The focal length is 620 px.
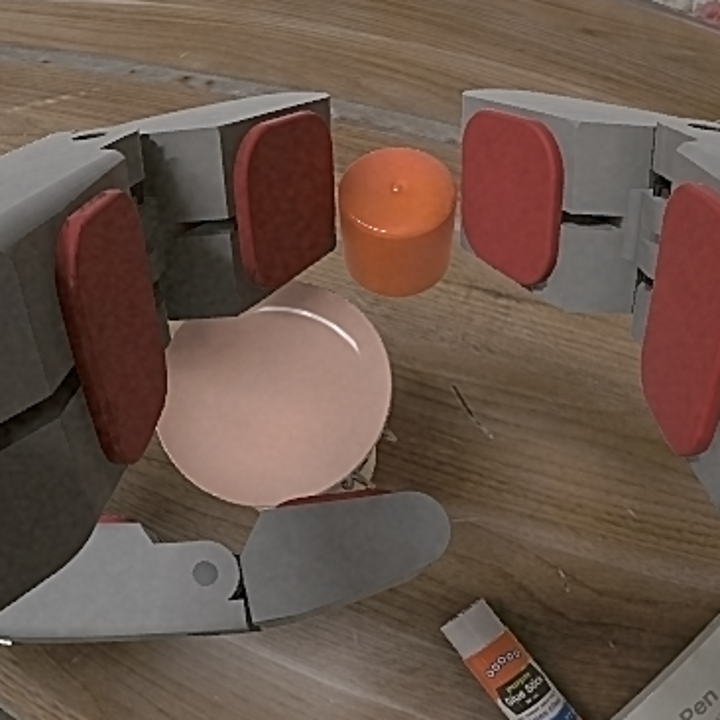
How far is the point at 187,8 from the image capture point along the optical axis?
521 millimetres

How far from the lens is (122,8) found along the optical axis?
1.749ft

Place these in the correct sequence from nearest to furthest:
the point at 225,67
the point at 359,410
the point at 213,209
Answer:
the point at 213,209
the point at 359,410
the point at 225,67

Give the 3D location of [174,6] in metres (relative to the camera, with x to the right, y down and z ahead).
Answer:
(-0.188, -0.341, 0.525)

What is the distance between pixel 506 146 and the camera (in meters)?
0.11

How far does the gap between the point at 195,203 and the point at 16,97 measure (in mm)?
534

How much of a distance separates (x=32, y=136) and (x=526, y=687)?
1.754ft

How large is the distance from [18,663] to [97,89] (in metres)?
0.45

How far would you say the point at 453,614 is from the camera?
30.1 centimetres

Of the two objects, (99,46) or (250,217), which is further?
(99,46)

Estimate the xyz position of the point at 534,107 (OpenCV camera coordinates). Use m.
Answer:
(0.031, -0.045, 0.103)

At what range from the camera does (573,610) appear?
0.30 m

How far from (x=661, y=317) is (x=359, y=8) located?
53.3 cm

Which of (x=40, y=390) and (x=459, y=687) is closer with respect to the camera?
(x=40, y=390)

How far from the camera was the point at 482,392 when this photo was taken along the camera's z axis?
34.9cm

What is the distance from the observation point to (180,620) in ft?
0.43

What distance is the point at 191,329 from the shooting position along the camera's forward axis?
0.870ft
